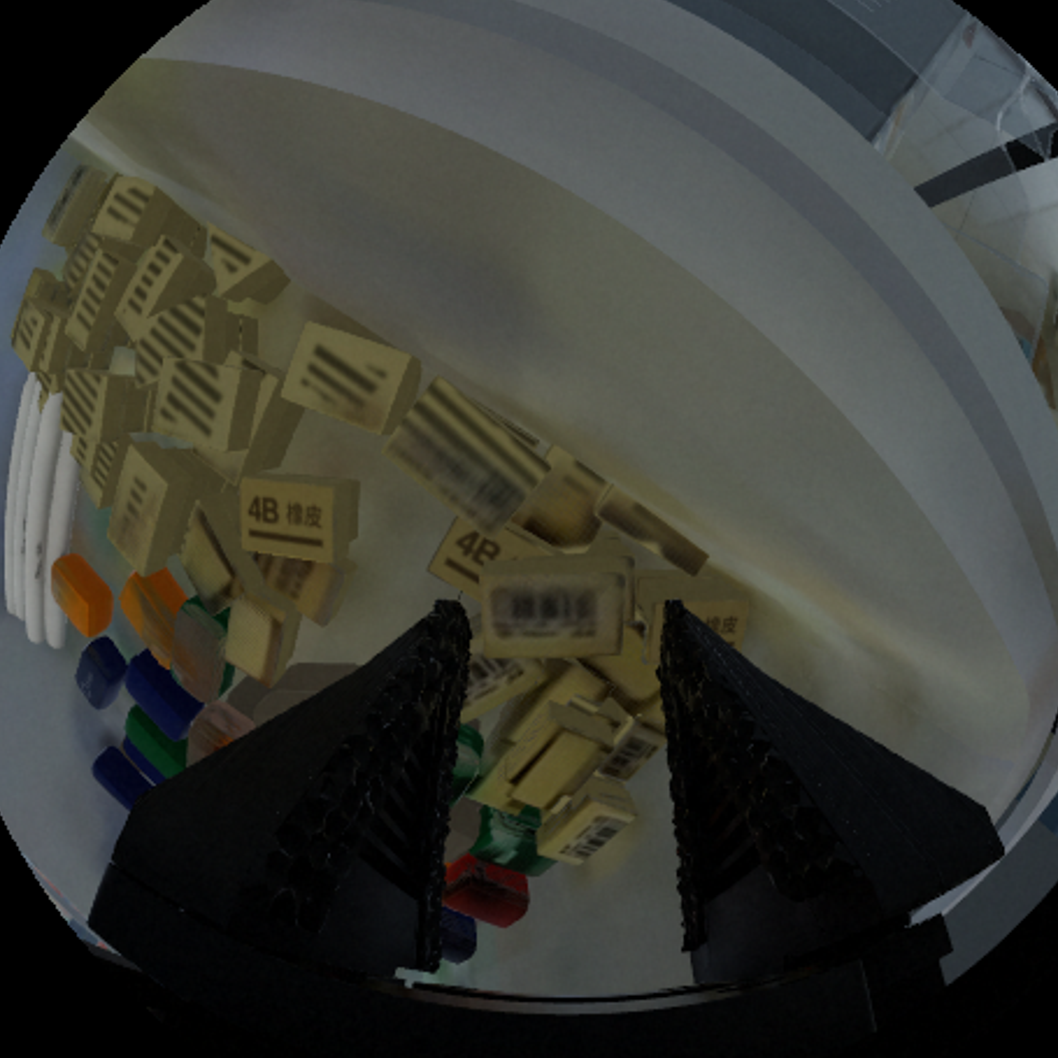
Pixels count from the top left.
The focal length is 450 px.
Give me the longest visible dimension of the cream eraser at pixel (540, 624). Use a full sentence. In the real world, the longest dimension of the cream eraser at pixel (540, 624) is about 0.031 m.
Tell me the distance from the viewpoint to the orange block at pixel (84, 594). Use a full sentence. The photo places the orange block at pixel (84, 594) at a depth of 0.101 m.
The cream eraser at pixel (540, 624) width? Use a full sentence. The real-world width of the cream eraser at pixel (540, 624) is close to 0.022 m.
Report the depth value at the dark blue block at pixel (96, 668). Use a full sentence. The distance between the camera and the dark blue block at pixel (96, 668) comes out to 0.106 m.
